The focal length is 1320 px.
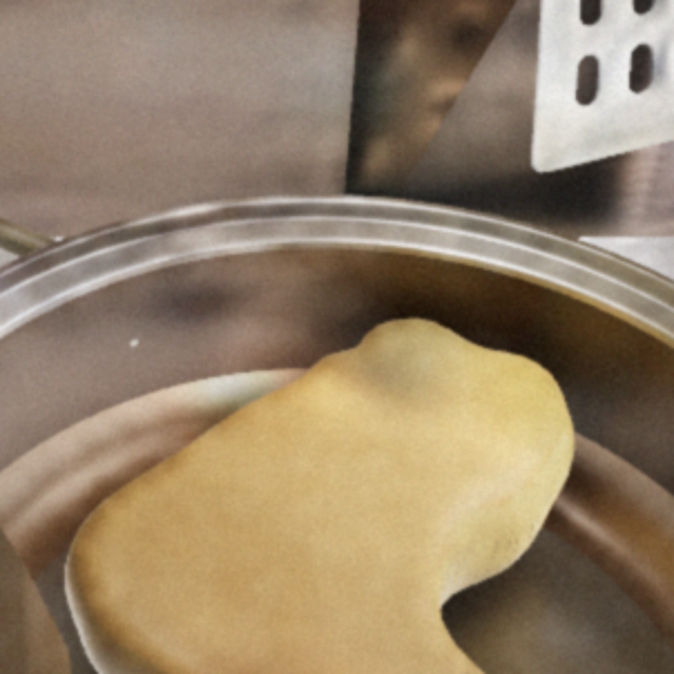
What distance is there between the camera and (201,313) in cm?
14.5

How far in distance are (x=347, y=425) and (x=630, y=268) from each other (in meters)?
0.04

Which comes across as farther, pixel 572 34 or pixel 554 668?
pixel 572 34

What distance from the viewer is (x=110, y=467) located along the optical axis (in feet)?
0.49

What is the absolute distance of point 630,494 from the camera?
148 millimetres

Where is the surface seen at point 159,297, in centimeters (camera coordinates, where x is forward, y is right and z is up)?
(14.1, -1.9, 0.4)

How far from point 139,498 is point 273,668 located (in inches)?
0.82

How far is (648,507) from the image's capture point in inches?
5.76

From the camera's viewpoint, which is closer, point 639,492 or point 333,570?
point 333,570

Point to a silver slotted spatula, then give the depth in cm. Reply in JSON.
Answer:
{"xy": [621, 114], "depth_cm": 18.4}

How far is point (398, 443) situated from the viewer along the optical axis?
129mm

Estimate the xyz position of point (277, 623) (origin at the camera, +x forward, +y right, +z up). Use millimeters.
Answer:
(115, -5, -25)

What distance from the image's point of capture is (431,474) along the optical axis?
12.7cm

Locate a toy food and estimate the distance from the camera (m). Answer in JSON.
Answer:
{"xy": [291, 585], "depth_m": 0.117}

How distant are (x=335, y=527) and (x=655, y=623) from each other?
40 mm

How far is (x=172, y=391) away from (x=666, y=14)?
0.09 meters

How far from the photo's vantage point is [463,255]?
0.14m

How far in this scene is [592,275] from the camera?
0.14 m

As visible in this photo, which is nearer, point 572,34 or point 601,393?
point 601,393
